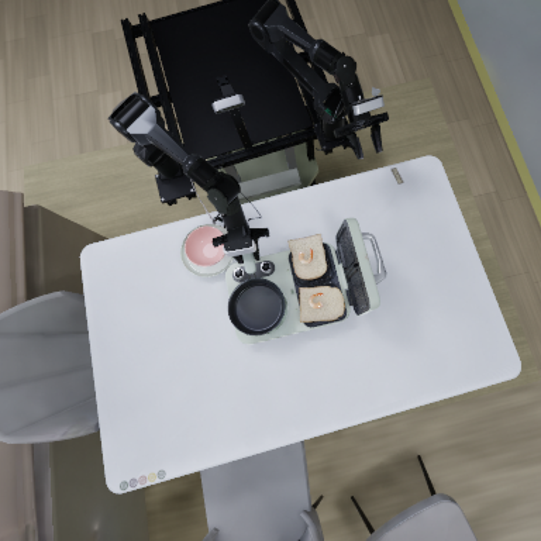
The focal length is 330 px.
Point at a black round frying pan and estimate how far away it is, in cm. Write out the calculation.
Position in the image: (264, 313)
Edges: (243, 332), (269, 280)
Size in the image = √((269 - 243)² + (332 - 280)²) = 58 px
Physical size ≈ 16.3 cm
Depth = focal length × physical size / size in the image = 330 × 16.3 / 58 = 92.7 cm
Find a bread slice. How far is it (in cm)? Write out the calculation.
Position in the image: (300, 269)
Edges: (304, 237), (313, 278)
Size in the image = √((313 - 304)² + (278 - 237)²) = 42 px
Physical size ≈ 13.2 cm
Depth = focal length × physical size / size in the image = 330 × 13.2 / 42 = 103.7 cm
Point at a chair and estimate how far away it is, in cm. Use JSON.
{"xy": [436, 510], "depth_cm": 114.3}
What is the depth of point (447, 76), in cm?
208.4
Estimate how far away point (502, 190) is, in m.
1.906
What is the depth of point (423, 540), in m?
1.121
